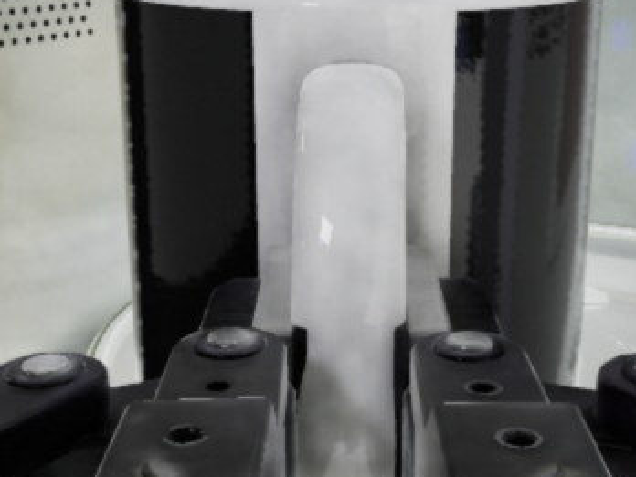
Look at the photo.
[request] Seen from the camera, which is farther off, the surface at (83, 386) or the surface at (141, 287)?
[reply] the surface at (141, 287)
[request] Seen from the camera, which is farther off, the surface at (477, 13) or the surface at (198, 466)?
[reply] the surface at (477, 13)
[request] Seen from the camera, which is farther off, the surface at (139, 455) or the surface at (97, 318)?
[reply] the surface at (97, 318)
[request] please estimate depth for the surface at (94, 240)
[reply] 15.2 inches
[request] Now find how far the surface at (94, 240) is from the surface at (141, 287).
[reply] 8.2 inches
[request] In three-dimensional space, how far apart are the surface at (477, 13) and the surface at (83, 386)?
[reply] 3.0 inches
